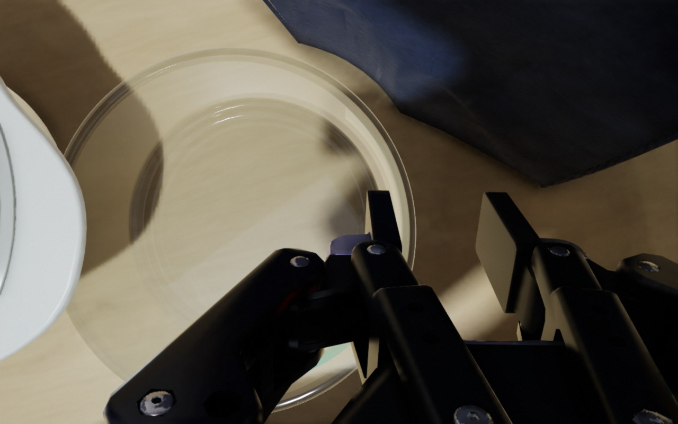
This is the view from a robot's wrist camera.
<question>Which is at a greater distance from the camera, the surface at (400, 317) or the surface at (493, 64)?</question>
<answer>Farther: the surface at (493, 64)</answer>
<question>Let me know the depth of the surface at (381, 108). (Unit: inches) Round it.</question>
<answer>About 11 inches from the camera.</answer>
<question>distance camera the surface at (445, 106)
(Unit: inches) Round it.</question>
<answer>10 inches or so.</answer>
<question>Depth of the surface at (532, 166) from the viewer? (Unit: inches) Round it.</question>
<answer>Roughly 10 inches from the viewpoint.</answer>
